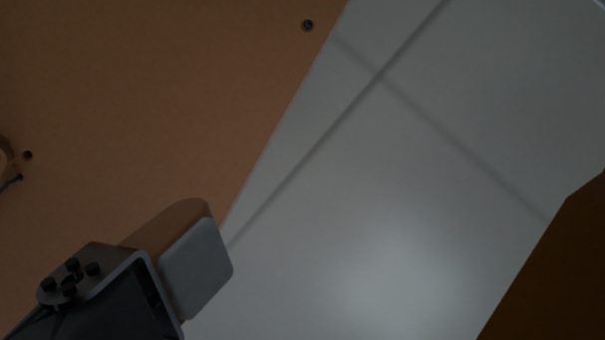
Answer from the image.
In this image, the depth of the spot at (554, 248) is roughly 8.8 centimeters.
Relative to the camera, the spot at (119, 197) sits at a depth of 68.9 centimeters.
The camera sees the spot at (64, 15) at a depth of 64.9 centimeters.
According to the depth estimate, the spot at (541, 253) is 9.0 centimeters from the camera.
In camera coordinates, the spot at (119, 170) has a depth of 68.2 centimeters.
